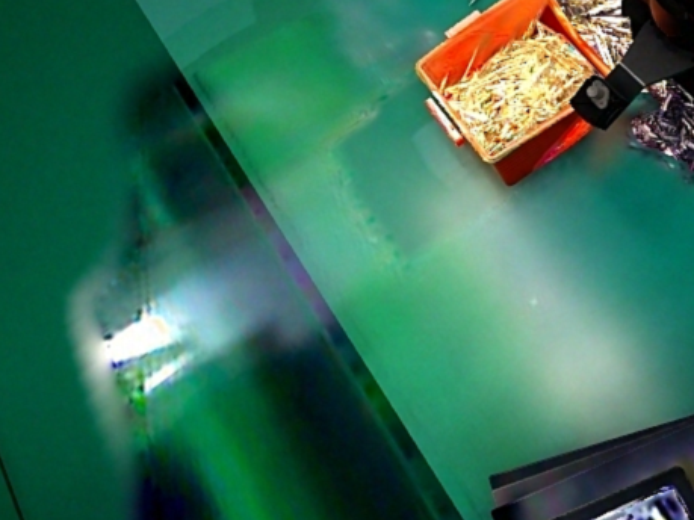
**Tell me: the orange container at pixel <475, 29> or the surface at <390, 27>, which is nearer the camera?**
The orange container at pixel <475, 29>.

**nearer the camera? the surface at <383, 50> or the surface at <545, 498>**
The surface at <545, 498>.

**Measure the surface at <502, 481> to the orange container at pixel <475, 29>, straight line. Report lengths in millimetres.**
354mm.

**Let me know the depth of the surface at <599, 148>. Report lengths in millimetres.**
665mm.

**What's the spatial distance between the surface at <545, 498> and the surface at <591, 254>? Report lengths in millimetres.**
221mm.

**Estimate, in the real 3D scene, the distance from the surface at <616, 244> to the surface at <599, 148>. Report lengths in millimetres.**
83mm.

